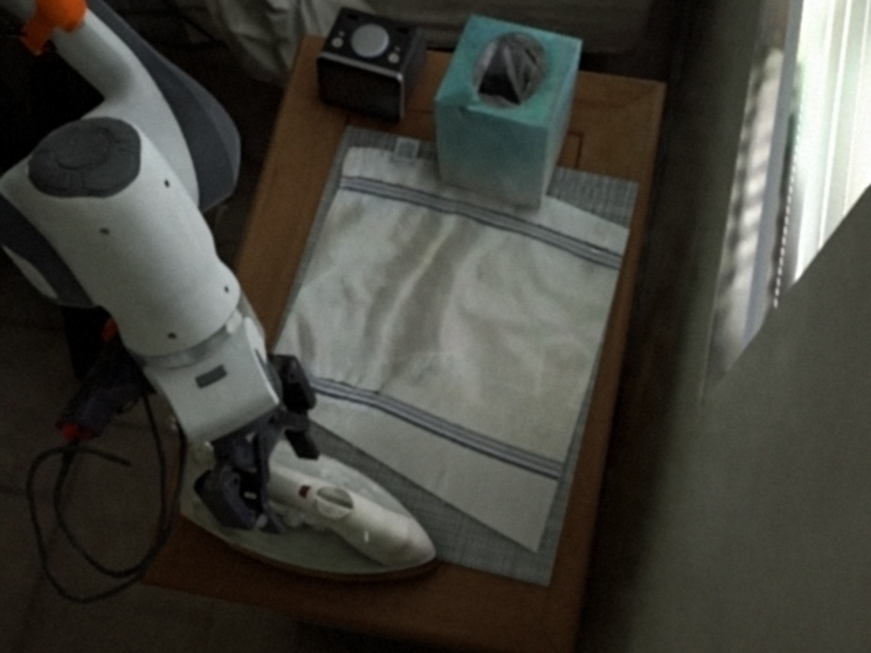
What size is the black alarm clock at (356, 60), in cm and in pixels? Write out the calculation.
Real size: about 11.2 cm
Edge pixels: (320, 50), (420, 79)
Size in the image = sqrt((420 - 320)^2 + (79 - 50)^2) = 104 px
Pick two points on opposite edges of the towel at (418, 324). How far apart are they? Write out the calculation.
Real size: about 31.6 cm
Edge pixels: (302, 283), (587, 386)
Size in the image = sqrt((587 - 302)^2 + (386 - 283)^2) = 303 px
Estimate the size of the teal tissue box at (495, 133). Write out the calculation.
Real size: about 16.6 cm
Edge pixels: (482, 194), (521, 26)
Size in the image = sqrt((521 - 482)^2 + (194 - 26)^2) = 172 px
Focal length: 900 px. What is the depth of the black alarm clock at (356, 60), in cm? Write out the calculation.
Distance = focal length * real size / size in the image = 900 * 11.2 / 104 = 96.9 cm
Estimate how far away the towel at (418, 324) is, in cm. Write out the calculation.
Distance = focal length * real size / size in the image = 900 * 31.6 / 303 = 93.9 cm
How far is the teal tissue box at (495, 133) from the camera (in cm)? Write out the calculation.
Distance = focal length * real size / size in the image = 900 * 16.6 / 172 = 86.9 cm
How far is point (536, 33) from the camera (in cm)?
87.5
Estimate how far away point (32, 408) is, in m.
1.605
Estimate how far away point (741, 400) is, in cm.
60.9
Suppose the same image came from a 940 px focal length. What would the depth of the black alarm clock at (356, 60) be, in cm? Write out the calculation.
Distance = focal length * real size / size in the image = 940 * 11.2 / 104 = 101.2 cm
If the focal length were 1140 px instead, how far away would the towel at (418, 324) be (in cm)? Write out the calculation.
Distance = focal length * real size / size in the image = 1140 * 31.6 / 303 = 118.9 cm
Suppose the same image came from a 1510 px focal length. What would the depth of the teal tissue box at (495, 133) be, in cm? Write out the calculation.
Distance = focal length * real size / size in the image = 1510 * 16.6 / 172 = 145.7 cm
